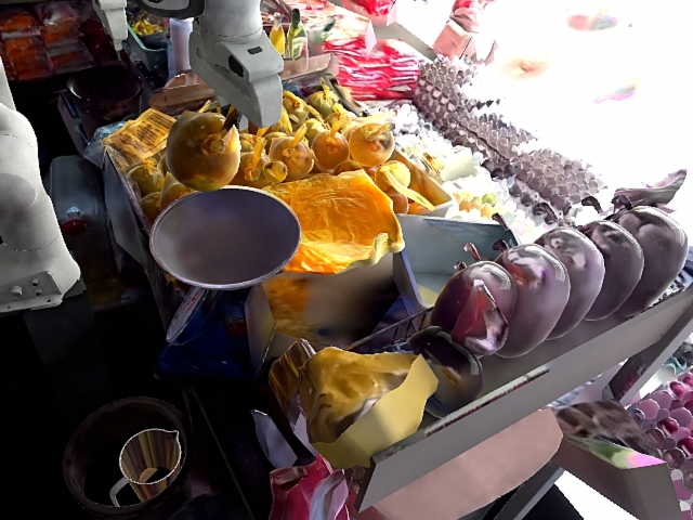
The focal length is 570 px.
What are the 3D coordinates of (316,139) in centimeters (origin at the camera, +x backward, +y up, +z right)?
(-155.1, 32.9, -8.1)

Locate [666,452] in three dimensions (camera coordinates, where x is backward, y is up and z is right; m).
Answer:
(-1.161, -0.392, 0.653)

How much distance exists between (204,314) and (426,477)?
1.630ft

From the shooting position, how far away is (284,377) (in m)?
1.079

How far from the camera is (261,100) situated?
806mm

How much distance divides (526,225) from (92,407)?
1430 mm

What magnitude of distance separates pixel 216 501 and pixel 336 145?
972 millimetres

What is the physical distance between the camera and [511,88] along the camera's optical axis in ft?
7.219

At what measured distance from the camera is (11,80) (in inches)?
76.84

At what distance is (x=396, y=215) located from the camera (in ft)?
4.470

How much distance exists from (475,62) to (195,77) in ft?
3.831

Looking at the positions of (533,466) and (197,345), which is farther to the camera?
(197,345)

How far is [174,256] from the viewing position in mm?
1022

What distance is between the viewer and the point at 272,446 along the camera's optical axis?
1.026m

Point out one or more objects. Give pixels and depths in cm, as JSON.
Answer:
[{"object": "grey weighing bowl", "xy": [194, 226], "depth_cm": 108.3}, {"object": "yellow bag", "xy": [365, 414], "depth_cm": 68.8}, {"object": "golden-yellow tied bag", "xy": [203, 143], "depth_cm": 90.7}]

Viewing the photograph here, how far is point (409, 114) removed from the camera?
7.367 feet

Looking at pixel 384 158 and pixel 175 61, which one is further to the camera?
pixel 175 61

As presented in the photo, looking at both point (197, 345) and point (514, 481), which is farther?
point (197, 345)
